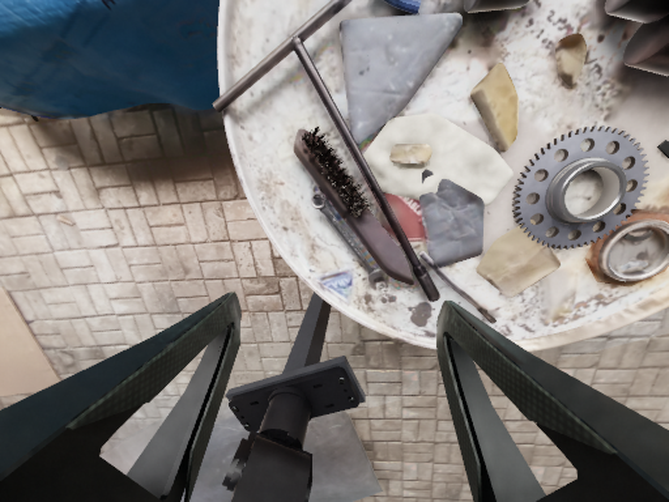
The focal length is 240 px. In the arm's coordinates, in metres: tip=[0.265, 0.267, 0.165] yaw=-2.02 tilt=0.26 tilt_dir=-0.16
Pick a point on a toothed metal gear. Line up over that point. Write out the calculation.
Toothed metal gear: at (557, 177)
Spot straight below the gripper: (350, 224)
Offset right in the image: about 0.199 m
Offset up in the image: about 0.055 m
Image right, in the arm's axes = (cos(yaw), sin(yaw)) = (cos(-2.02), sin(-2.02)) = (-0.434, -0.901)
Image up, in the arm's axes = (-sin(yaw), cos(yaw)) = (0.901, -0.434)
Move = offset right * image right + offset up * image up = 0.199 * (-0.434, -0.901) + 0.055 * (0.901, -0.434) = (-0.037, -0.203) m
Goal = tip + move = (0.265, 0.267) + (-0.037, -0.203) = (0.228, 0.064) m
Length of the move = sqrt((-0.037)^2 + (-0.203)^2) = 0.206 m
Already lined up (within 0.02 m)? 0.206 >= 0.02, so no
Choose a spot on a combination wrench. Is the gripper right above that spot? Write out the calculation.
Combination wrench: at (366, 267)
Spot straight below the gripper: (350, 224)
Offset right in the image: about 0.022 m
Offset up in the image: about -0.054 m
Image right, in the arm's axes = (cos(yaw), sin(yaw)) = (cos(-2.02), sin(-2.02)) = (-0.434, -0.901)
Image up, in the arm's axes = (-sin(yaw), cos(yaw)) = (0.901, -0.434)
Move = offset right * image right + offset up * image up = 0.022 * (-0.434, -0.901) + (-0.054) * (0.901, -0.434) = (-0.058, 0.004) m
Goal = tip + move = (0.265, 0.267) + (-0.058, 0.004) = (0.207, 0.271) m
Length of the move = sqrt((-0.058)^2 + 0.004^2) = 0.058 m
Lined up (within 0.02 m)? 0.058 >= 0.02, so no
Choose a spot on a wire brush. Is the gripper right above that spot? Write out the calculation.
Wire brush: at (303, 149)
Spot straight below the gripper: (350, 224)
Offset right in the image: about -0.051 m
Offset up in the image: about 0.074 m
Image right, in the arm's axes = (cos(yaw), sin(yaw)) = (cos(-2.02), sin(-2.02)) = (-0.434, -0.901)
Image up, in the arm's axes = (-sin(yaw), cos(yaw)) = (0.901, -0.434)
Move = offset right * image right + offset up * image up = -0.051 * (-0.434, -0.901) + 0.074 * (0.901, -0.434) = (0.089, 0.014) m
Goal = tip + move = (0.265, 0.267) + (0.089, 0.014) = (0.354, 0.281) m
Length of the move = sqrt(0.089^2 + 0.014^2) = 0.090 m
Lined up (within 0.02 m)? 0.090 >= 0.02, so no
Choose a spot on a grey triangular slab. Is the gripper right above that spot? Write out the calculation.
Grey triangular slab: at (373, 54)
Spot straight below the gripper: (350, 224)
Offset right in the image: about 0.013 m
Offset up in the image: about 0.157 m
Image right, in the arm's axes = (cos(yaw), sin(yaw)) = (cos(-2.02), sin(-2.02)) = (-0.434, -0.901)
Image up, in the arm's axes = (-sin(yaw), cos(yaw)) = (0.901, -0.434)
Move = offset right * image right + offset up * image up = 0.013 * (-0.434, -0.901) + 0.157 * (0.901, -0.434) = (0.136, -0.080) m
Goal = tip + move = (0.265, 0.267) + (0.136, -0.080) = (0.401, 0.187) m
Length of the move = sqrt(0.136^2 + (-0.080)^2) = 0.158 m
Lined up (within 0.02 m)? 0.158 >= 0.02, so no
